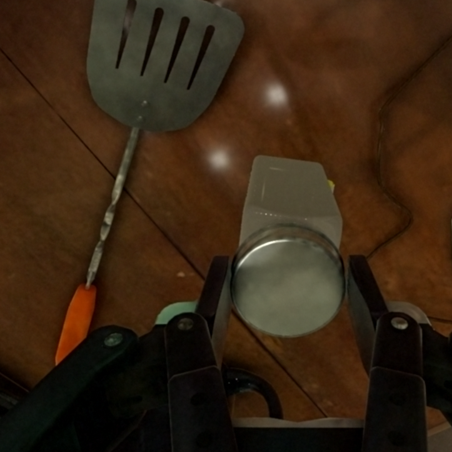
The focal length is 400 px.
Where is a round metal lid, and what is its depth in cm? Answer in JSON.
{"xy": [279, 269], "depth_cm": 14.4}
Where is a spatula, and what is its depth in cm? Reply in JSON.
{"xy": [169, 102], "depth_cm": 22.9}
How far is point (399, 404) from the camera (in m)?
0.083
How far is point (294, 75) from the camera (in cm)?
23.5
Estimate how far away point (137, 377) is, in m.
0.106
